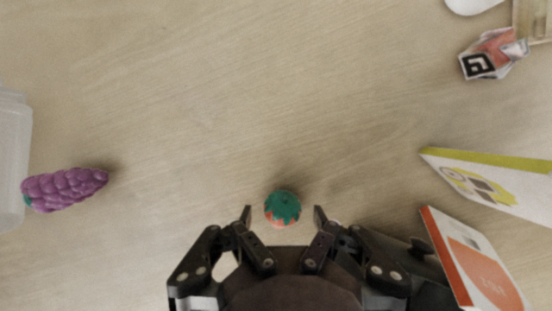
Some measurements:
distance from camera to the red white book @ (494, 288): 0.161 m.
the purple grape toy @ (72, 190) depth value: 0.178 m.
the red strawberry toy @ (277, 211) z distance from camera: 0.176 m.
